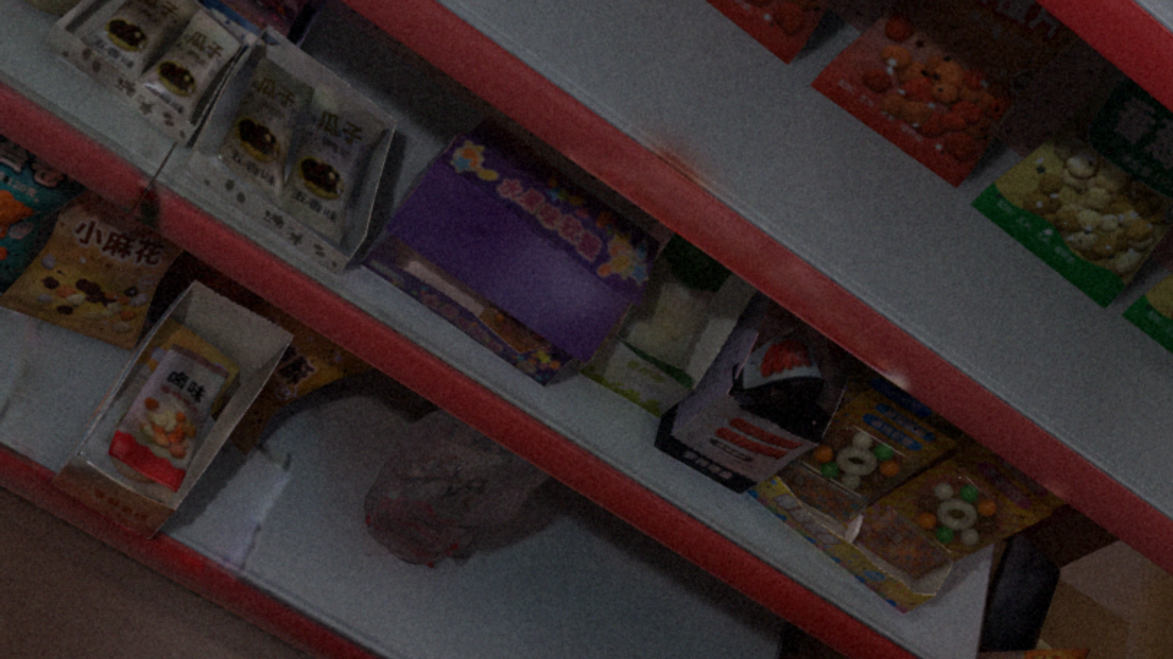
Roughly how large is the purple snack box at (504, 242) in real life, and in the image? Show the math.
True span ≈ 20.8 cm
Edges: (413, 181), (618, 319)
Apparent span = √((618 - 413)² + (319 - 181)²) = 247 px
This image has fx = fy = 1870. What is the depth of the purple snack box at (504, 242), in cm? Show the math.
Distance from the camera = focal length × true span / apparent span = 1870 × 20.8 / 247 = 157.5 cm
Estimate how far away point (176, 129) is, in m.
1.536
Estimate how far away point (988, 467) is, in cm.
172.4
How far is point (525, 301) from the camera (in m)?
1.599
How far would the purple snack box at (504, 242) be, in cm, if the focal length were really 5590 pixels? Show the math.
Distance from the camera = focal length × true span / apparent span = 5590 × 20.8 / 247 = 470.7 cm
